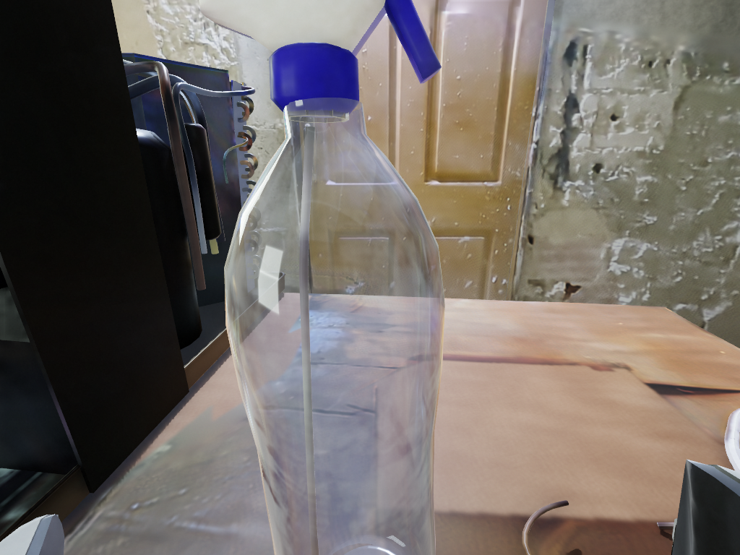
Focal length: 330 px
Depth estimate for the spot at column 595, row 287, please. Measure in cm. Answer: About 137.7 cm.
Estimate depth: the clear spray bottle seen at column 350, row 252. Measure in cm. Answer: The camera is 8.8 cm from the clear spray bottle seen at column 350, row 252.
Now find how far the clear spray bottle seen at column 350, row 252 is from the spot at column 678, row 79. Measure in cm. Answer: I get 161.3 cm.
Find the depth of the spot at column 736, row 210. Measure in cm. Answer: Somewhere near 123.5 cm.
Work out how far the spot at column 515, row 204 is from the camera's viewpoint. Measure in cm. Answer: The camera is 129.5 cm from the spot at column 515, row 204.
